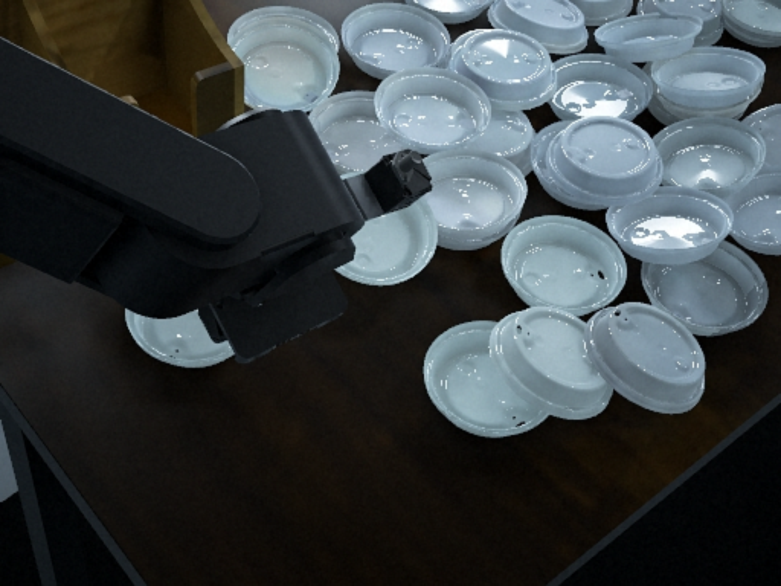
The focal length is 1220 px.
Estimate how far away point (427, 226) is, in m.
0.86
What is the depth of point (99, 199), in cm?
46.8
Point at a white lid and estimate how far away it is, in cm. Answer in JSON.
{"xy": [421, 98], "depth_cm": 96.2}
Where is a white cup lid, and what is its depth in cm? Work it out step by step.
Pixel: (559, 376)
Endpoints: (525, 309), (571, 419)
Apparent size = √((571 − 525)² + (419 − 309)²) = 119 px
Real size ≈ 8.0 cm
Distance from the camera = focal length × real size ÷ apparent size = 1220 × 8.0 ÷ 119 = 82.0 cm
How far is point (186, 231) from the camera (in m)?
0.48
